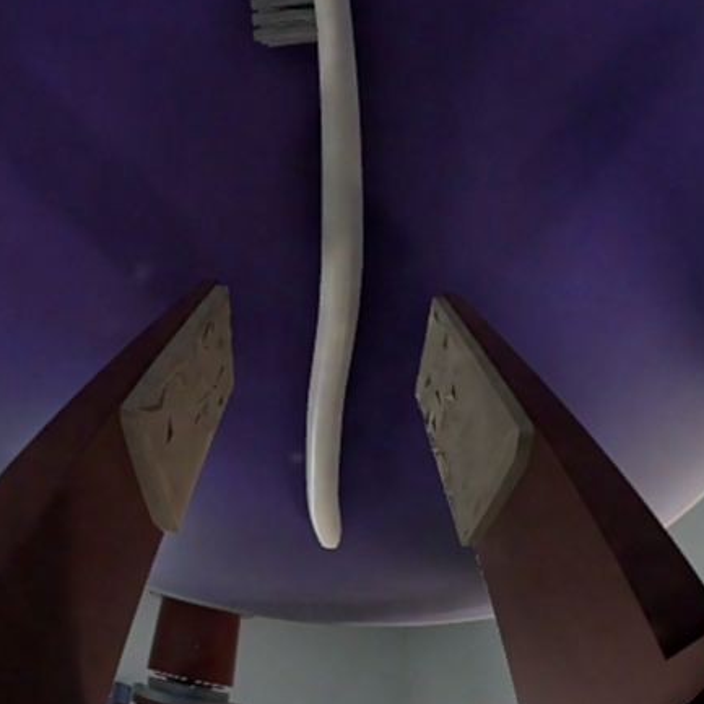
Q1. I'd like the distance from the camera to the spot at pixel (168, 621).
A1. Approx. 12.3 inches.

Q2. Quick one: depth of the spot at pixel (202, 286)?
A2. Approx. 2.4 inches.

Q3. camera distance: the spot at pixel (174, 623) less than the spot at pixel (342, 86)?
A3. No.

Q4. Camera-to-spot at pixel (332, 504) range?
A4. Approx. 4.5 inches.

